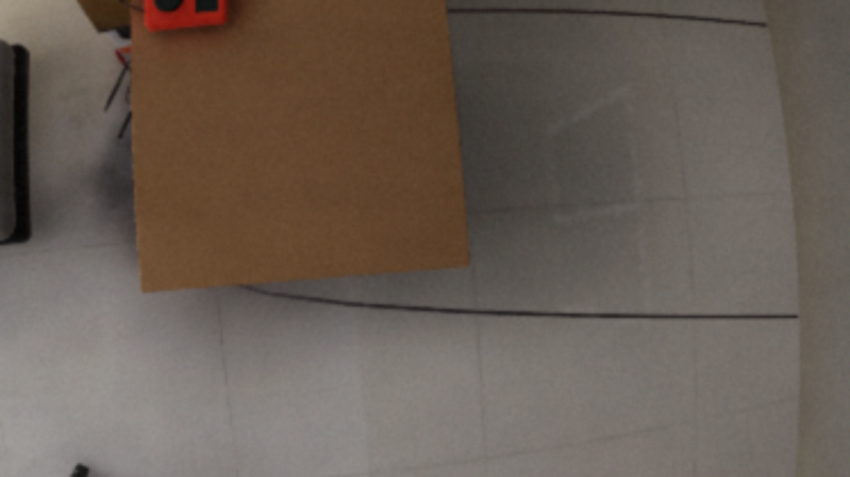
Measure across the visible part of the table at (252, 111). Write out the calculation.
Actual span ≈ 50.9 cm
Opposite edges: (132, 121), (456, 95)
Span in pixels = sqrt((456 - 132)^2 + (121 - 95)^2) = 325 px
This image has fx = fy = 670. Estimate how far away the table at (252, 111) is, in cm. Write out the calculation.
Distance from the camera = focal length * actual span / span in pixels = 670 * 50.9 / 325 = 104.9 cm
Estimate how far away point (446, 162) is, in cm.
102.0
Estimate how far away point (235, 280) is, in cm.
98.6
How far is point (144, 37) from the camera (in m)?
0.964
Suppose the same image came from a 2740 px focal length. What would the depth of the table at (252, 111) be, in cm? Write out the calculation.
Distance from the camera = focal length * actual span / span in pixels = 2740 * 50.9 / 325 = 429.1 cm
